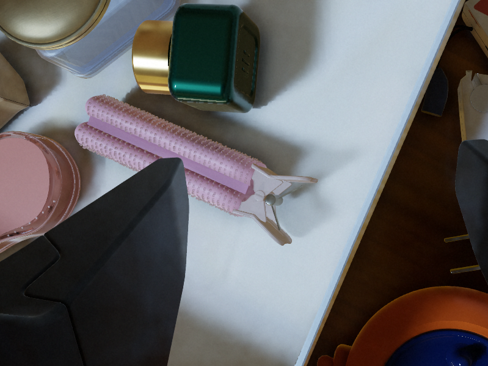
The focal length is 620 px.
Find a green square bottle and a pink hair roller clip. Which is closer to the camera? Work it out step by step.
Green square bottle: at (229, 75), depth: about 23.6 cm
Pink hair roller clip: at (133, 131), depth: about 26.0 cm
Comparison: 23.6 < 26.0
Closer to the camera: green square bottle
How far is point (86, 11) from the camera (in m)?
0.240
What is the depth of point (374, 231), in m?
0.264
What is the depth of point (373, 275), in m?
0.263
